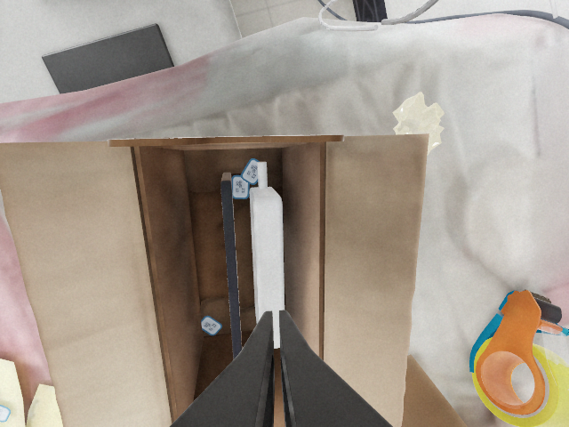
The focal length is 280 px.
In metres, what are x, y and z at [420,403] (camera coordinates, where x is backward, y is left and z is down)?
(-0.321, -0.155, 0.217)

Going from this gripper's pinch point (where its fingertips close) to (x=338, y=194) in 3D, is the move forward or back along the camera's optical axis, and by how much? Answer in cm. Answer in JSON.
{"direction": "forward", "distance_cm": 4.7}

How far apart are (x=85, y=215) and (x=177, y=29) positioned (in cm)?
49.5

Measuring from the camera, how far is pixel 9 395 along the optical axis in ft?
0.967

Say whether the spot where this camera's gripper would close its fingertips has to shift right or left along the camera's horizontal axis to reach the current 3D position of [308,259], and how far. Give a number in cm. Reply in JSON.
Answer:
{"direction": "right", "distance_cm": 2.0}

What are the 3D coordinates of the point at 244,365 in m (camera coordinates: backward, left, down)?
(-0.069, 0.010, 0.037)

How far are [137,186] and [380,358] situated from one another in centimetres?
17.3

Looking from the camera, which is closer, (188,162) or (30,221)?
(30,221)

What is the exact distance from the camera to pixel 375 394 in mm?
181

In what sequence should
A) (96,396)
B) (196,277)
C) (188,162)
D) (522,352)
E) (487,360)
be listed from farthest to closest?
(487,360) → (522,352) → (196,277) → (188,162) → (96,396)

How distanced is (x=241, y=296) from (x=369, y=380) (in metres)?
0.169

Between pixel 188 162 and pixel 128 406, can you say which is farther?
pixel 188 162

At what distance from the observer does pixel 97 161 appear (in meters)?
0.133

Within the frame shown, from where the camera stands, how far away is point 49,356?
0.457 ft

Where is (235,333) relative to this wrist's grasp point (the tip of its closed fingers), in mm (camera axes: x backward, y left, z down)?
(-120, 37, 55)

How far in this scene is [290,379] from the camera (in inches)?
2.43

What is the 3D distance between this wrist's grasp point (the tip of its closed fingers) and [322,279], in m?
0.071

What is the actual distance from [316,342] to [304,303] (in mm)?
34

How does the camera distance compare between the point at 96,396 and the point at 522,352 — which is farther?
the point at 522,352

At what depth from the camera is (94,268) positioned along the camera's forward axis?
141 mm

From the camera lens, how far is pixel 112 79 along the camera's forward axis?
491 millimetres

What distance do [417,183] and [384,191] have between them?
0.054 ft

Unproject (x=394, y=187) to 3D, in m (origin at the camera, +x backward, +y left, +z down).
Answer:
(-0.148, -0.058, -0.014)

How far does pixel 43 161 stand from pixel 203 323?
23.5cm

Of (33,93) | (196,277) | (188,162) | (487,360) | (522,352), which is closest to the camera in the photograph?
(188,162)

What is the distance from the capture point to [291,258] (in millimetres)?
269

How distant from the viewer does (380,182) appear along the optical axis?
150mm
